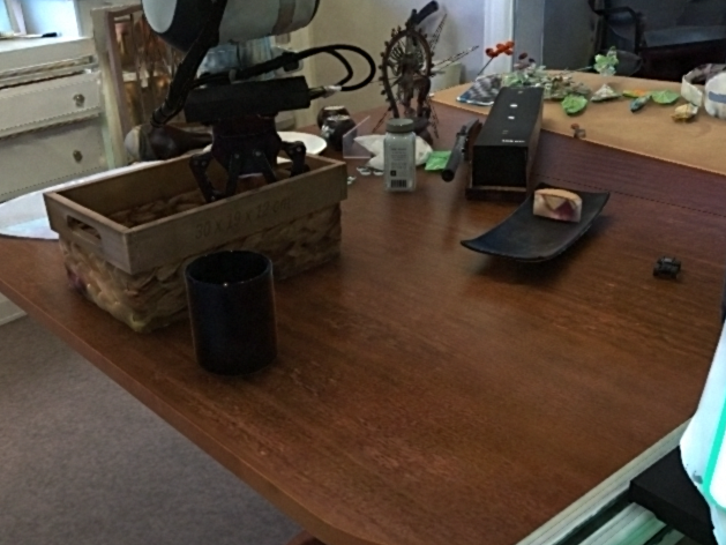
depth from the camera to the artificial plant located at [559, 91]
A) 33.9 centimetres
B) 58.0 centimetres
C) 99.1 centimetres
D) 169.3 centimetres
D
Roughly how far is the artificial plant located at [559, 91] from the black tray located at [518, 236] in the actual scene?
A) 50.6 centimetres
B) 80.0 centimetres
B
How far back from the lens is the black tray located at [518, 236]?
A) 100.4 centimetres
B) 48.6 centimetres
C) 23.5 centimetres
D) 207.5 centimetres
A
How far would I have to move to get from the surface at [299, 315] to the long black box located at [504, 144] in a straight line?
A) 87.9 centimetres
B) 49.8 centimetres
B
